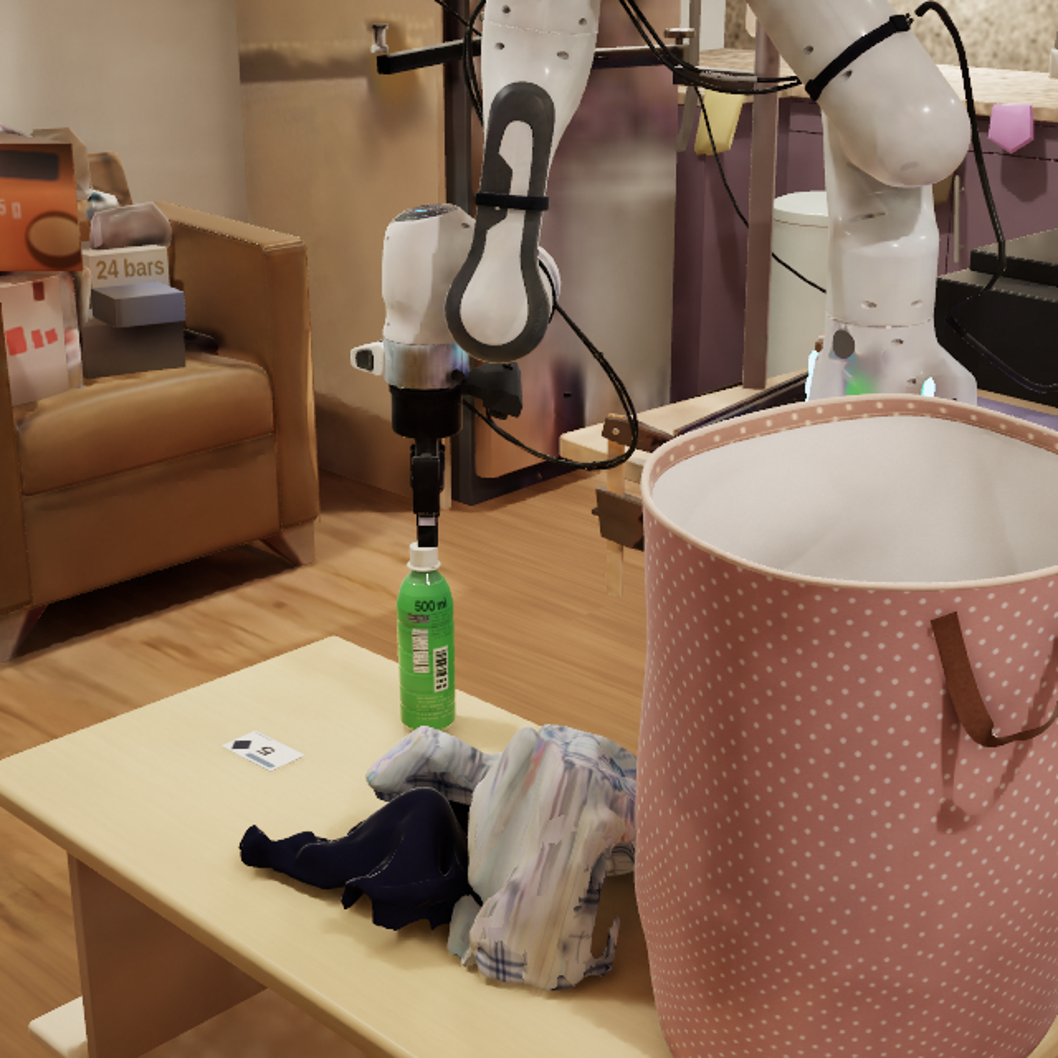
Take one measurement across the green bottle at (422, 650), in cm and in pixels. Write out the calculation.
True span: about 6.1 cm
Endpoints: (398, 651), (454, 649)
Apparent span = sqrt((454 - 398)^2 + (651 - 649)^2) = 56 px
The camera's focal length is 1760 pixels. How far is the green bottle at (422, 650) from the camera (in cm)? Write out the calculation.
Depth = focal length * true span / apparent span = 1760 * 6.1 / 56 = 191.7 cm
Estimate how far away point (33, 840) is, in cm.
260.2
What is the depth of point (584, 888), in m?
1.488
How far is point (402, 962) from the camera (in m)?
1.538
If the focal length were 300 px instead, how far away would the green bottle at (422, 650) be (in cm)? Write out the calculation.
Depth = focal length * true span / apparent span = 300 * 6.1 / 56 = 32.7 cm
